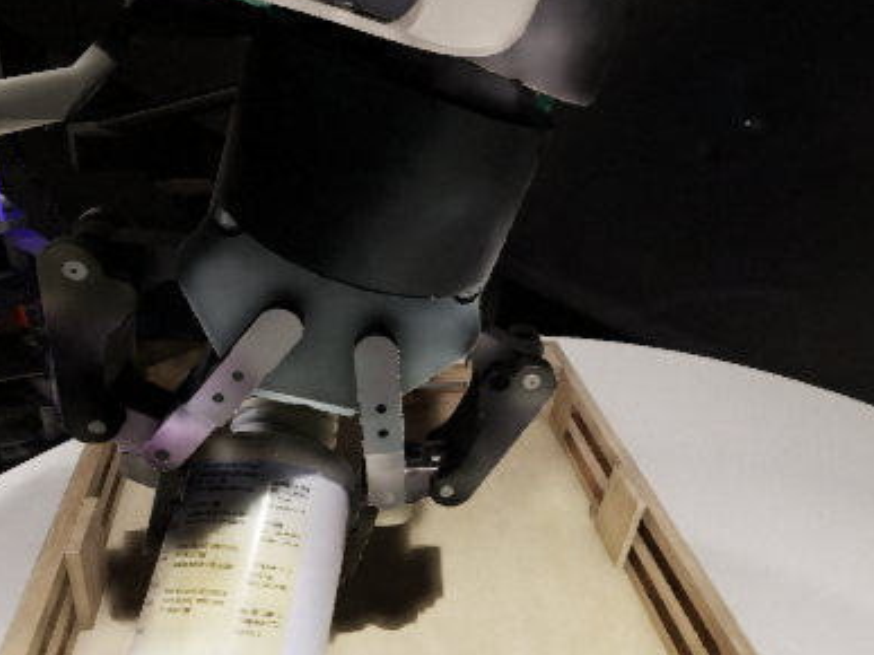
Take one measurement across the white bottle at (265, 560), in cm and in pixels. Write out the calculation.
True size ~ 5.3 cm
Edge pixels: (162, 542), (338, 574)
Apparent size = sqrt((338 - 162)**2 + (574 - 542)**2) = 179 px
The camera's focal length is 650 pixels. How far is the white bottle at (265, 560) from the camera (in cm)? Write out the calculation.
Distance from the camera = focal length * true size / apparent size = 650 * 5.3 / 179 = 19.2 cm
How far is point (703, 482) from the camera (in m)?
0.44
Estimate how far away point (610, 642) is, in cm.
31.8
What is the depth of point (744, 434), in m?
0.50
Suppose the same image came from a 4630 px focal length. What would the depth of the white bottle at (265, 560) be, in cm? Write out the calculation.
Distance from the camera = focal length * true size / apparent size = 4630 * 5.3 / 179 = 137.1 cm
